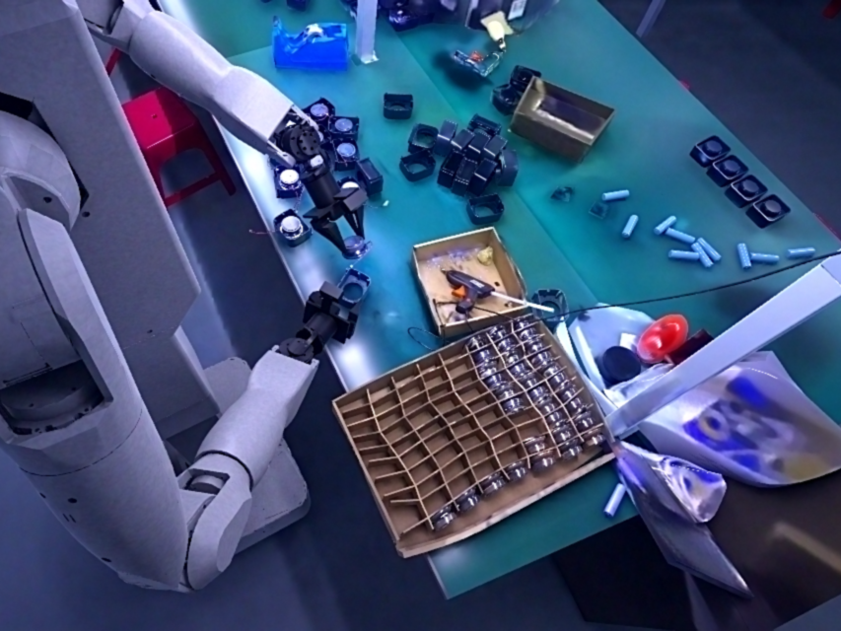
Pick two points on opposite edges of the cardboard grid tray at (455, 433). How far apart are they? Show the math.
Physical size ≈ 49.2 cm
Edge pixels: (367, 482), (585, 381)
Size in pixels = sqrt((585 - 367)^2 + (482 - 381)^2) = 240 px
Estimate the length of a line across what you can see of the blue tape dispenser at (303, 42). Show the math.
Physical size ≈ 20.8 cm
Edge pixels: (272, 42), (348, 44)
Size in pixels = sqrt((348 - 272)^2 + (44 - 42)^2) = 76 px
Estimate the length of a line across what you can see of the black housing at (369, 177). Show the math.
Physical size ≈ 9.3 cm
Edge pixels: (356, 160), (380, 192)
Size in pixels = sqrt((380 - 356)^2 + (192 - 160)^2) = 40 px
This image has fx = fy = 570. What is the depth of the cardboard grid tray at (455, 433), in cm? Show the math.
Depth = focal length * physical size / size in pixels = 570 * 49.2 / 240 = 116.8 cm
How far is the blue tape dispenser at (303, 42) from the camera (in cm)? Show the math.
Depth = focal length * physical size / size in pixels = 570 * 20.8 / 76 = 156.0 cm
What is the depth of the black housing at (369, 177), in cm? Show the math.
Depth = focal length * physical size / size in pixels = 570 * 9.3 / 40 = 132.5 cm
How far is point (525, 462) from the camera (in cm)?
107.5
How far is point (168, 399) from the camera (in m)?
0.980
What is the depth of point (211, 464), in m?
0.785
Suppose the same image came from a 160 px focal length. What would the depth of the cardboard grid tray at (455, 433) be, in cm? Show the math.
Depth = focal length * physical size / size in pixels = 160 * 49.2 / 240 = 32.8 cm
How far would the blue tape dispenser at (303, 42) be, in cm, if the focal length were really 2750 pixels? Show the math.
Depth = focal length * physical size / size in pixels = 2750 * 20.8 / 76 = 752.6 cm
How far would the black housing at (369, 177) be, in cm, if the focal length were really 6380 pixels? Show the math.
Depth = focal length * physical size / size in pixels = 6380 * 9.3 / 40 = 1483.4 cm
